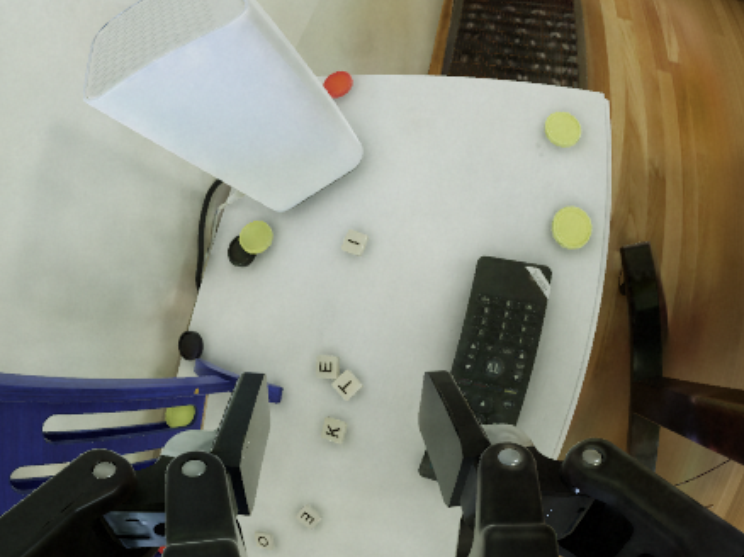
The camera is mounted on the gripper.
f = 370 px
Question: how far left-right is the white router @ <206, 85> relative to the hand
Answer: Approximately 7.0 cm to the left.

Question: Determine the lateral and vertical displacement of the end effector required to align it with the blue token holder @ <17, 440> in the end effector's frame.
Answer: In the end effector's frame, pointing the fingers straight at the blue token holder @ <17, 440> calls for a shift of 17.3 cm to the left and 6.5 cm down.

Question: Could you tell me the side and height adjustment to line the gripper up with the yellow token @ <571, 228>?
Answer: Move the gripper 17.5 cm to the right and 3.5 cm up.

